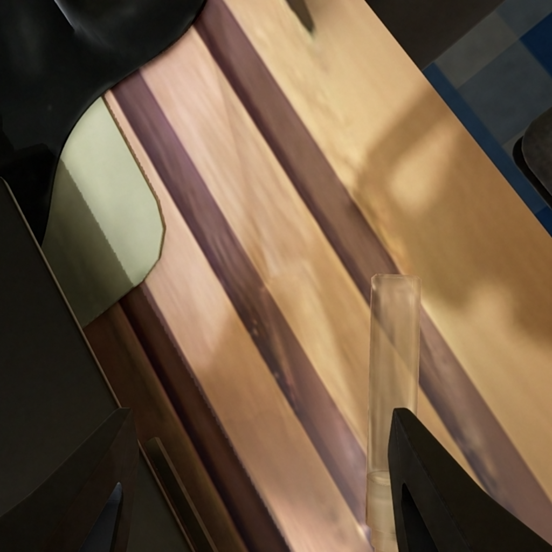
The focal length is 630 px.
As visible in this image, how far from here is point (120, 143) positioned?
227mm

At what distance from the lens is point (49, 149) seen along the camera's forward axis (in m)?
0.238

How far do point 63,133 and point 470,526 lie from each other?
20.2 cm

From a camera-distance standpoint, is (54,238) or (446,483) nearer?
(446,483)

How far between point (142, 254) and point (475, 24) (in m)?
0.322

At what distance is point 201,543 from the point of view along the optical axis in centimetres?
19.6

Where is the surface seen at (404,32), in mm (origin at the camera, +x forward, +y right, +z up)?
(392, 80, 151)

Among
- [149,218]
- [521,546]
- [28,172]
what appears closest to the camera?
[521,546]

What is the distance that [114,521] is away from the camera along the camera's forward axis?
11.9 cm

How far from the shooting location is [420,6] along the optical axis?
38.2 cm

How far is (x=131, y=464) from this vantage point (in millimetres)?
129

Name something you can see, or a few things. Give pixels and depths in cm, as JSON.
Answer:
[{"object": "pale green mat", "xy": [82, 253], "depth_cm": 23.4}, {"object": "clear slender tube", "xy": [388, 322], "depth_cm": 17.3}]

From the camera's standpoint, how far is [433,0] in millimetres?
381

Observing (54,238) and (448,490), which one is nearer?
(448,490)

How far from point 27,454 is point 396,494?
0.124m

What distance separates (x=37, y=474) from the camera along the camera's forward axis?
0.195 metres

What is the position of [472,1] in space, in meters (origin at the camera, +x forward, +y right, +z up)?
(0.398, 0.124, 0.173)
